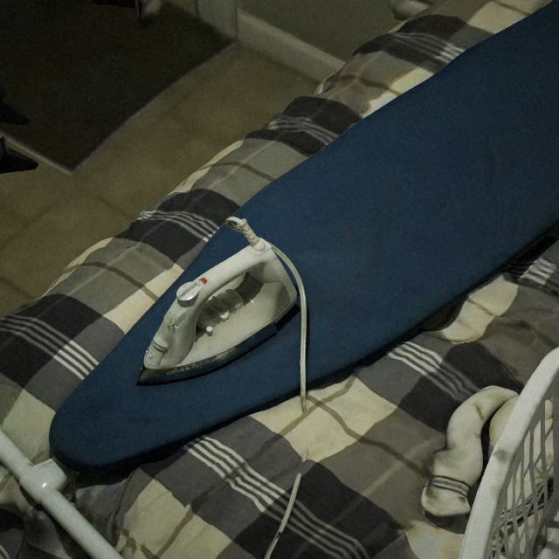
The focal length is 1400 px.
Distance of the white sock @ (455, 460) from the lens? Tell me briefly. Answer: It's about 182 centimeters away.
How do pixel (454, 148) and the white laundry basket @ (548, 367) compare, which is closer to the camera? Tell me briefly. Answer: The white laundry basket @ (548, 367) is closer.
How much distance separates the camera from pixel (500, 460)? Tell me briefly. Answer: Somewhere near 159 centimeters.
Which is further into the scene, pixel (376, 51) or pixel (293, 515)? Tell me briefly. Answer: I think pixel (376, 51).
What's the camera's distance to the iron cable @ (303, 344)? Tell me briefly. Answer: 194 centimeters, roughly.
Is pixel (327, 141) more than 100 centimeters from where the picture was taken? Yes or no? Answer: yes
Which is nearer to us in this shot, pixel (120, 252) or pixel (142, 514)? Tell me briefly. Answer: Pixel (142, 514).
